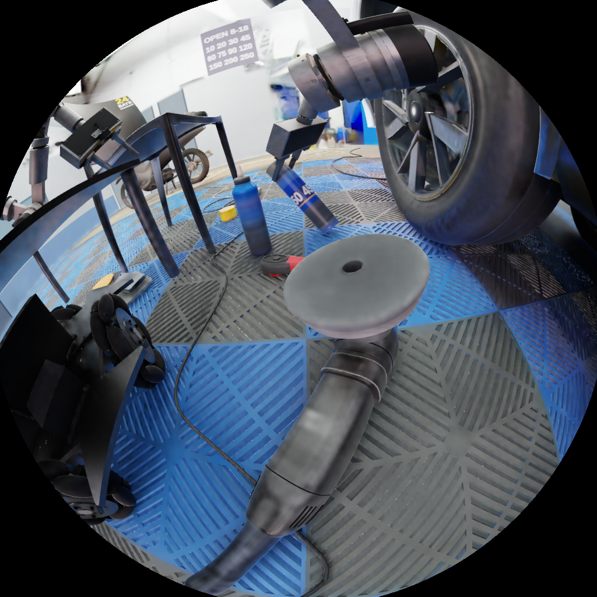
[request] Under 5.7 centimeters from the camera, the dark grey cord near (296, 532)?
[reply] No.
[request] Give me the depth of the blue bottle near (249, 201).
[reply] 44.7 centimeters from the camera.
[request] the depth at point (142, 450)?
[reply] Somewhere near 21.3 centimeters.
[request] Which one is more distant from the lens: the dark grey rotary polisher near (351, 306) or point (497, 395)?
[reply] Point (497, 395) is farther.
[request] What's the camera depth reading for point (407, 260)?
[reply] Estimated at 18.0 centimeters.
